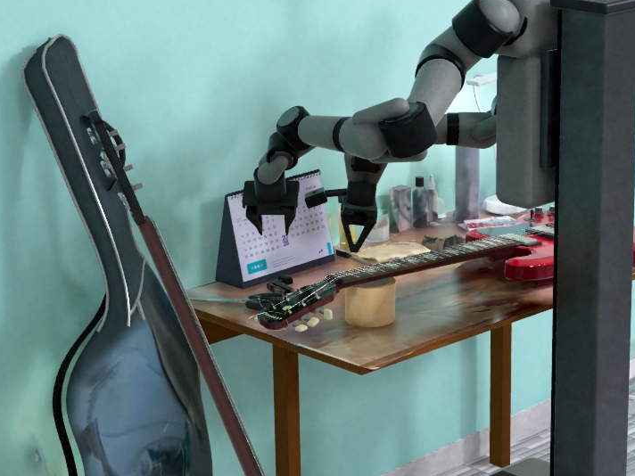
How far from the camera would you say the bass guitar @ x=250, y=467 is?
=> approximately 3.01 m
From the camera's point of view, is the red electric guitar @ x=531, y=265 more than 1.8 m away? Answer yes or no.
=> yes
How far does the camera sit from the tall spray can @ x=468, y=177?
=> approximately 4.11 m
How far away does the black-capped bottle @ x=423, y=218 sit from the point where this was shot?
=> approximately 4.10 m
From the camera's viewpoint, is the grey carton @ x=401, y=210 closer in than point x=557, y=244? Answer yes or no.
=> no
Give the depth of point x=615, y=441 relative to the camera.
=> approximately 3.58 m
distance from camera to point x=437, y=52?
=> approximately 3.36 m
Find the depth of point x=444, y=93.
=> approximately 3.28 m
